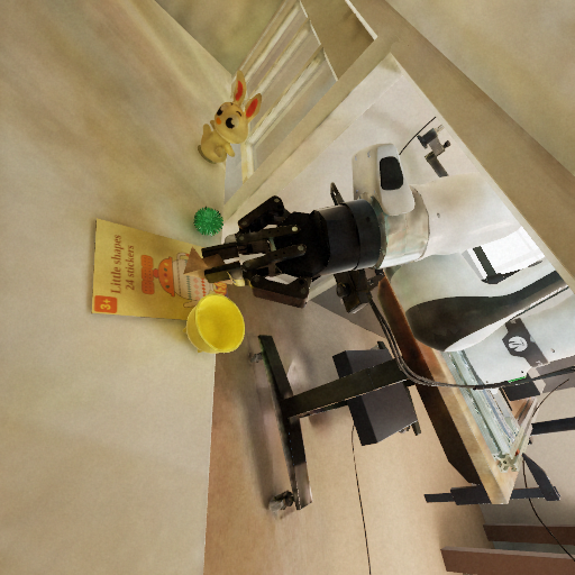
How much greater is the camera distance to the yellow bunny figurine at pixel (x=237, y=128) than to the yellow cup at pixel (x=216, y=316) in metres? Format: JSON
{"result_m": 0.10}
What's the depth of the green spiky ball at pixel (x=207, y=224) in this frame in metres? Format: JSON
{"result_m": 0.36}
How far from the camera would you say the small brown faceted ornament at pixel (x=210, y=262) is in metres? Format: JSON
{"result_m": 0.29}
Going by depth from the camera, is the surface at (x=220, y=127) the nearer one relative to the surface at (x=326, y=128)? Format: JSON
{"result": false}
Roughly how far is the yellow bunny figurine at pixel (x=237, y=128) from the small brown faceted ornament at pixel (x=210, y=262) in the actual scene in metres? Format: JSON
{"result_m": 0.25}
What's the camera depth reading for the surface at (x=522, y=325) in metres? Format: JSON
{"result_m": 0.67}
